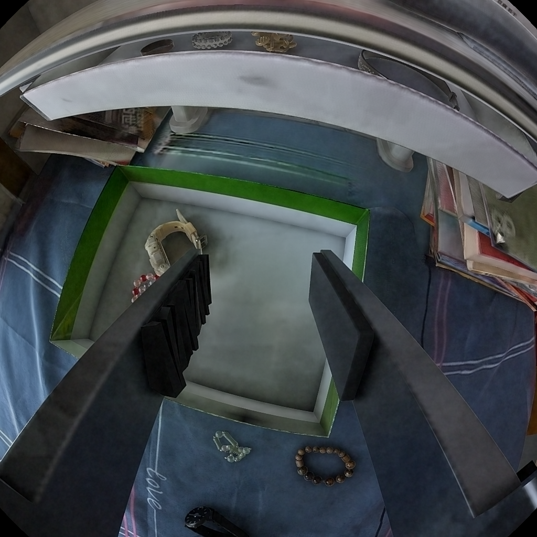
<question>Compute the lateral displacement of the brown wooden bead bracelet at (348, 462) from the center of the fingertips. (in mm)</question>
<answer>It's 91 millimetres to the right.</answer>
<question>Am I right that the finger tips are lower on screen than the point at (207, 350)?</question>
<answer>Nope.</answer>
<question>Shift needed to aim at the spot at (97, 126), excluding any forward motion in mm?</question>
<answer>The move is 246 millimetres to the left and 135 millimetres up.</answer>
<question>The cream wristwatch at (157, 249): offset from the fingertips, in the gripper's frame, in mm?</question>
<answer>The fingertips will meet the cream wristwatch at (157, 249) after a gripper-frame move of 106 millimetres to the left, 31 millimetres down and 143 millimetres forward.</answer>
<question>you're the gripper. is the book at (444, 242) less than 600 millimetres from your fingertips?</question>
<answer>yep</answer>
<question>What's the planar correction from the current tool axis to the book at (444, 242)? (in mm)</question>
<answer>The sideways and vertical offset from the gripper's axis to the book at (444, 242) is 200 millimetres to the right and 21 millimetres down.</answer>
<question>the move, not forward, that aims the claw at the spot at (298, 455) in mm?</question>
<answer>Move 35 millimetres to the right and 224 millimetres down.</answer>
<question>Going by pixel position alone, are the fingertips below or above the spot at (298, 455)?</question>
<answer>In the camera image, the fingertips are above the spot at (298, 455).</answer>
